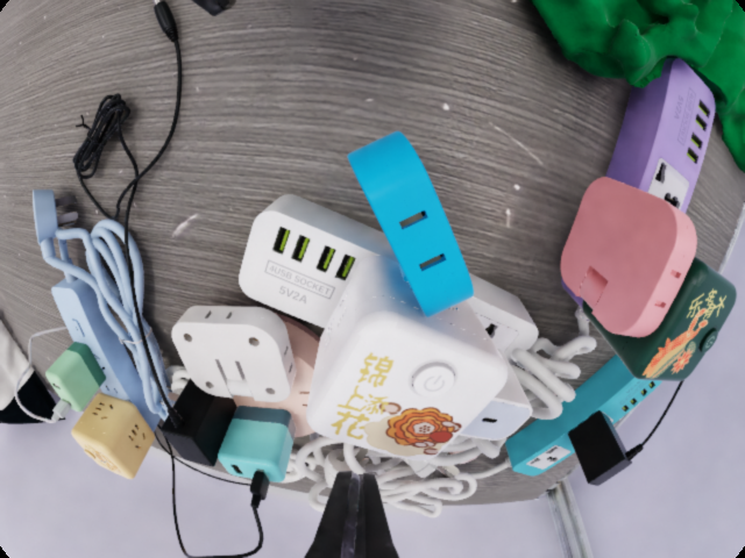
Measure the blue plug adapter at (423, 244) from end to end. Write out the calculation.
True size ≈ 5.1 cm
Opposite edges: (375, 140), (452, 306)
Apparent size = √((452 − 375)² + (306 − 140)²) = 183 px
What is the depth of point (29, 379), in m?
0.254
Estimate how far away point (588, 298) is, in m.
0.117
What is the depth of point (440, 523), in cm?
34.7
